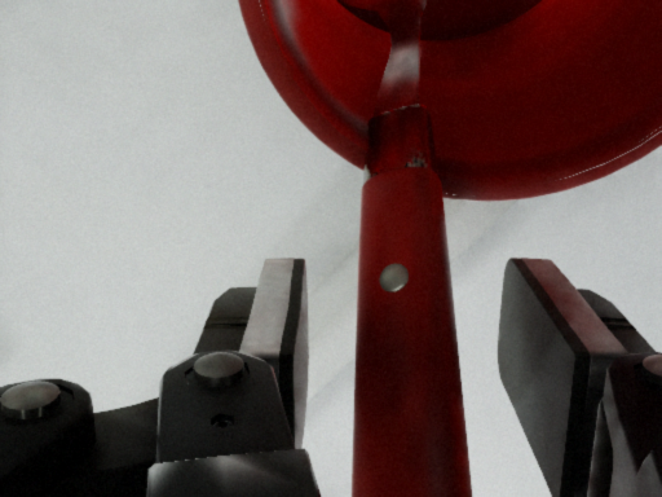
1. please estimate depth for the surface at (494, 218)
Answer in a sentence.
The z-distance from the camera to the surface at (494, 218) is 20.9 cm.
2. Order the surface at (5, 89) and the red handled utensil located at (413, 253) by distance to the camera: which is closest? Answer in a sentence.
Comparing how far the surface at (5, 89) and the red handled utensil located at (413, 253) are from the camera, the nearer is the red handled utensil located at (413, 253).
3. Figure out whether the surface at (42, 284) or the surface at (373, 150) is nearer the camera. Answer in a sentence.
Comparing the surface at (373, 150) and the surface at (42, 284), the smaller distance from the camera belongs to the surface at (373, 150).
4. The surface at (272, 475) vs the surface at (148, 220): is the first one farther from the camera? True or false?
false
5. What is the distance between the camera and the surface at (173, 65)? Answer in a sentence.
The surface at (173, 65) has a depth from the camera of 21.1 cm.
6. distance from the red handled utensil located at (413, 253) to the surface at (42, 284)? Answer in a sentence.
The red handled utensil located at (413, 253) and the surface at (42, 284) are 16.5 cm apart.
